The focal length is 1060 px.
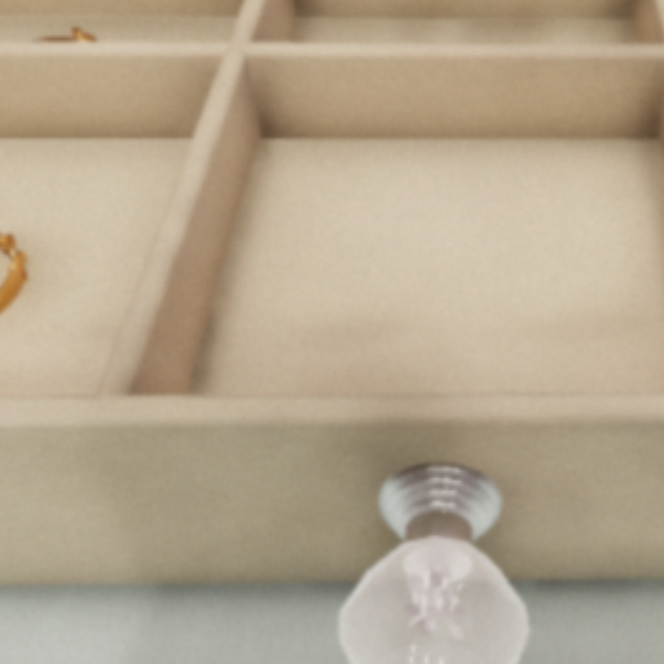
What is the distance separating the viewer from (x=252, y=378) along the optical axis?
147 mm

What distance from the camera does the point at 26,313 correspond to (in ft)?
0.526

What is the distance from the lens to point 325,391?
0.471 ft

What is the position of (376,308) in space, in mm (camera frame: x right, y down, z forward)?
(7, -4, 154)

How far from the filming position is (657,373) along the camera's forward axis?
139 millimetres

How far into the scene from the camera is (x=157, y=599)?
130 mm

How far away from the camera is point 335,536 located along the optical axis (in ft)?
0.396

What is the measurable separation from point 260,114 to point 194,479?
85 mm

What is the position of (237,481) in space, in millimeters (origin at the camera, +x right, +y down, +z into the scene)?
(-9, 15, 115)

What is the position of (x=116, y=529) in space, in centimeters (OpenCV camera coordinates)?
(-2.2, 2.1, 12.3)

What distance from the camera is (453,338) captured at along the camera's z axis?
148 mm

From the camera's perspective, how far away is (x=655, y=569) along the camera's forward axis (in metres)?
0.121

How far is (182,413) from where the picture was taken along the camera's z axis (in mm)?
109
